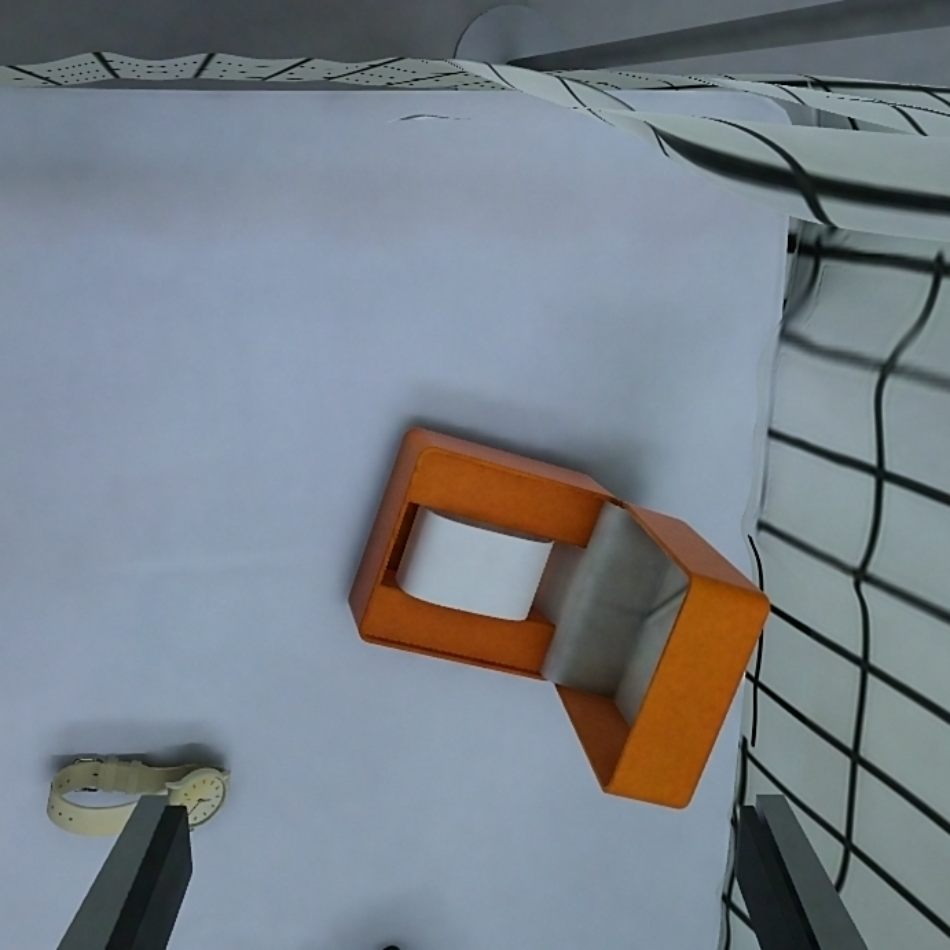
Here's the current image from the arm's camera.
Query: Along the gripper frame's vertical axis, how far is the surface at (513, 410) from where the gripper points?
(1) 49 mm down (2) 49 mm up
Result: (1) 49 mm down
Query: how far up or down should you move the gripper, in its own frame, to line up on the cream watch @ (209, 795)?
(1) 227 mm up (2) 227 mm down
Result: (2) 227 mm down
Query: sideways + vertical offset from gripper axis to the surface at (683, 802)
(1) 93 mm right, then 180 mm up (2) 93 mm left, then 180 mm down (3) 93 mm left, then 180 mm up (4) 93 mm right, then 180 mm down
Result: (4) 93 mm right, then 180 mm down
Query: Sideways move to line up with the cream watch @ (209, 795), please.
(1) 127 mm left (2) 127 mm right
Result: (1) 127 mm left
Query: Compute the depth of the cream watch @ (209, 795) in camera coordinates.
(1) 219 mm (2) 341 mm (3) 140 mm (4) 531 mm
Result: (4) 531 mm
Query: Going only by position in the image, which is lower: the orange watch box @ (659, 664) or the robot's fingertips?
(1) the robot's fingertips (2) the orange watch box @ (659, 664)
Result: (1) the robot's fingertips
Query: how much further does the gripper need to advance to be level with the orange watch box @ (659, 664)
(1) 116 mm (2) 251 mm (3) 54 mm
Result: (2) 251 mm
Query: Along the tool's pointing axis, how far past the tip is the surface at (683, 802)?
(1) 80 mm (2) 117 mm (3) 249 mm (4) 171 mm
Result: (3) 249 mm
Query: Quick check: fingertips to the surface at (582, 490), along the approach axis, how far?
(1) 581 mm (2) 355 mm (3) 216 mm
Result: (2) 355 mm
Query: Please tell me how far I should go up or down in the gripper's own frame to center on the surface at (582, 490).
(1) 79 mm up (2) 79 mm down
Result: (2) 79 mm down
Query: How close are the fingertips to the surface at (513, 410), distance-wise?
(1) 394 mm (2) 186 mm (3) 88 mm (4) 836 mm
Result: (1) 394 mm
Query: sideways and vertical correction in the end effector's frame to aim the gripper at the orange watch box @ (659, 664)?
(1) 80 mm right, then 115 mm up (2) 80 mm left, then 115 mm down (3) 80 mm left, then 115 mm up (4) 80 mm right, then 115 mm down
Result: (4) 80 mm right, then 115 mm down
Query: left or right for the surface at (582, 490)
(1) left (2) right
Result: (2) right
